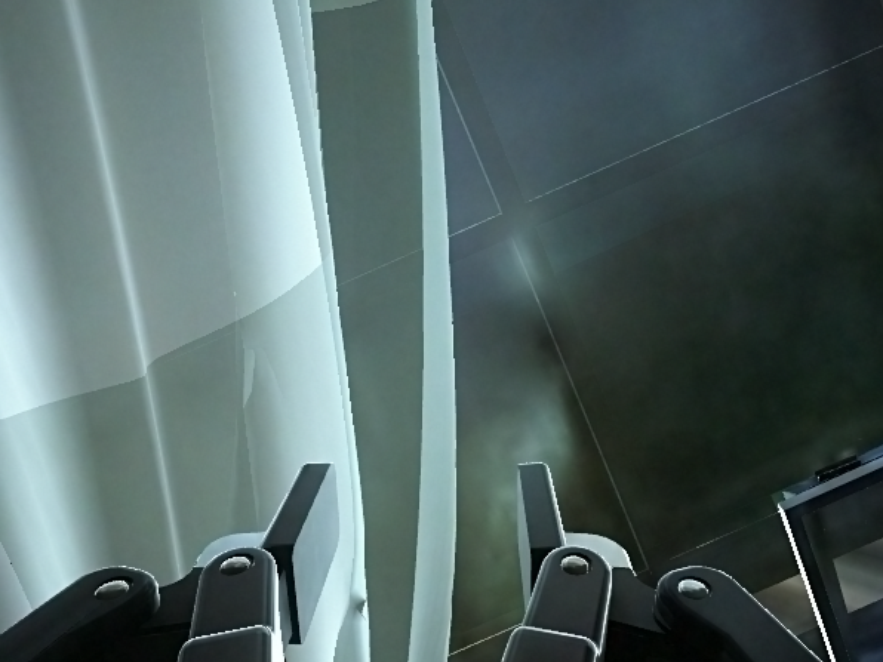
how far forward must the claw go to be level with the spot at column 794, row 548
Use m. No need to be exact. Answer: 0.24 m
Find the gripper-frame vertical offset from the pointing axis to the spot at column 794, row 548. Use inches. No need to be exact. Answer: 7 in down
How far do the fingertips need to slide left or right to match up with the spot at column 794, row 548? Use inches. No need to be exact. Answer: 9 in to the right
